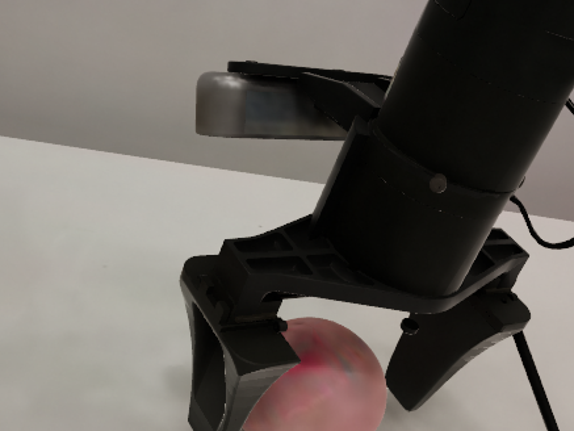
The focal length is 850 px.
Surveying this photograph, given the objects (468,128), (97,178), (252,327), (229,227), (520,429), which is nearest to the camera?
(468,128)

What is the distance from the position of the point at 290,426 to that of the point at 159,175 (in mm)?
346

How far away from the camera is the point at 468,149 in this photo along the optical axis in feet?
0.905

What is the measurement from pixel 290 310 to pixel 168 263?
83 mm

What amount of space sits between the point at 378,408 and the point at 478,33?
0.168 meters

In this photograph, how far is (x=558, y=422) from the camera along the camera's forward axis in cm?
42.4

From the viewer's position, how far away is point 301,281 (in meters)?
0.287

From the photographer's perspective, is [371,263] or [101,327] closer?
[371,263]

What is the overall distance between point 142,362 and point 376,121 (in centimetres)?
18.0

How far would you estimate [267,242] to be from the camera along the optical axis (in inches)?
11.90

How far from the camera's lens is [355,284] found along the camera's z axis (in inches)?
11.55

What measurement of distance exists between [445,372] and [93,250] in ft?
0.776

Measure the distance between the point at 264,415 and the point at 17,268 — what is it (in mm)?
197

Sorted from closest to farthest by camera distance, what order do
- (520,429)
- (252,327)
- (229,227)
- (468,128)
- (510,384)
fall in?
(468,128)
(252,327)
(520,429)
(510,384)
(229,227)

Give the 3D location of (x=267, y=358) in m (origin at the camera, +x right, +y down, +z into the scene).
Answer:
(-0.006, 0.047, 0.283)

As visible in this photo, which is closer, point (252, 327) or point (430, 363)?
point (252, 327)

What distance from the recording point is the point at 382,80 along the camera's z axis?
0.356 metres

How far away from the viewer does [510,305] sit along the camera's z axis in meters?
0.363

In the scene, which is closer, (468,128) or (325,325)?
(468,128)

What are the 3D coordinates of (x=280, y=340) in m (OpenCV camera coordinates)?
(-0.002, 0.043, 0.292)

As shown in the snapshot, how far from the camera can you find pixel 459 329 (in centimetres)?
36.8

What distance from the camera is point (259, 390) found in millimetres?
303

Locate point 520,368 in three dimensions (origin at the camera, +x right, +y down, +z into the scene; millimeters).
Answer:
(130, 85, 469)
